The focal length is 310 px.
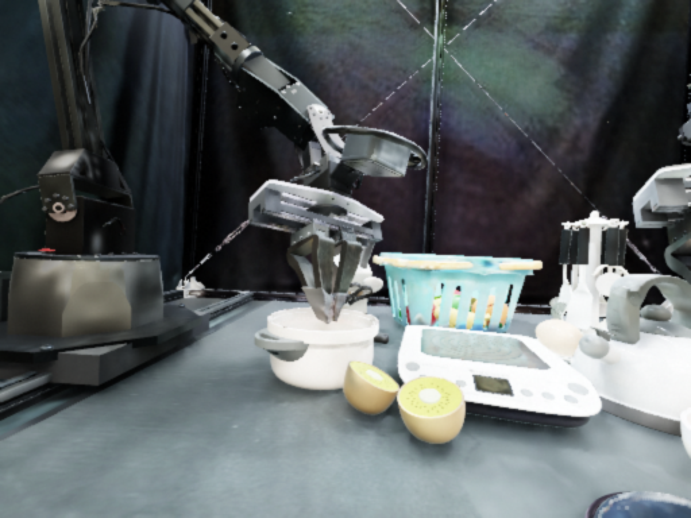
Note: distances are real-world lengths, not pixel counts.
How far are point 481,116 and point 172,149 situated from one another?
2.432ft

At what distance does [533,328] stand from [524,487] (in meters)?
0.484

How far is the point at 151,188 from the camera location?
62.5 centimetres

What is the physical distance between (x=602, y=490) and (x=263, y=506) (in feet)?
0.615

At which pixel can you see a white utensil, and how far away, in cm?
[603,289], 46.6 cm

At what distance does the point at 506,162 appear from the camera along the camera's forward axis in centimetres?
75.8

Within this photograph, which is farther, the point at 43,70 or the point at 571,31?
the point at 571,31

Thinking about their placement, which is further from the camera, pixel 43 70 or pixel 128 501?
pixel 43 70

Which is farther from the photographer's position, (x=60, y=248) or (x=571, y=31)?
(x=571, y=31)

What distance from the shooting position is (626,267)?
0.754 m

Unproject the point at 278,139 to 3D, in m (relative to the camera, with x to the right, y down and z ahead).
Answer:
(-0.169, -0.302, 0.774)

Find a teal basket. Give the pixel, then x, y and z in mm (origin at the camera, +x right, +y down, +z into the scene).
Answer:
(419, 279), at (114, 32, 475)

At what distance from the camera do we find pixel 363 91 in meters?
0.765

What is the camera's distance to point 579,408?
219 millimetres

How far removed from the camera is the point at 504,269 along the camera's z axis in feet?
1.565

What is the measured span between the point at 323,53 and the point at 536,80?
531 mm

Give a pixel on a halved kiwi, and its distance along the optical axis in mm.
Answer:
(361, 383), 229 mm

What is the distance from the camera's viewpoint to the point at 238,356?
358 mm

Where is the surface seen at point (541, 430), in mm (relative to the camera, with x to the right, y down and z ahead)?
(148, 130, 231)

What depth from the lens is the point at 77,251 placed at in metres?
0.299
